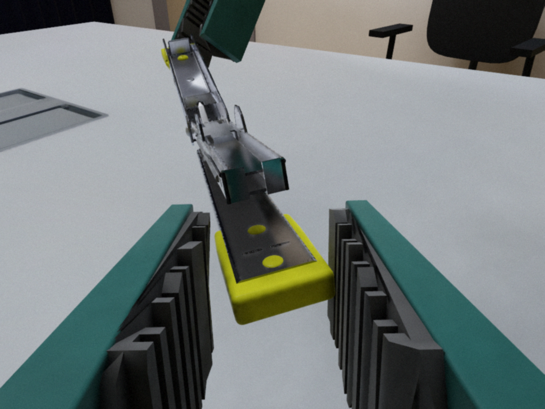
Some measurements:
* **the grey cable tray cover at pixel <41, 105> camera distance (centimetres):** 78
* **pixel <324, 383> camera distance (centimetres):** 27
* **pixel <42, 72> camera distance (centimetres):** 100
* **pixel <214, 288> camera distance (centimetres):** 35
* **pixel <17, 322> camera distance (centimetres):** 32
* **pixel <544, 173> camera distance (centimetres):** 53
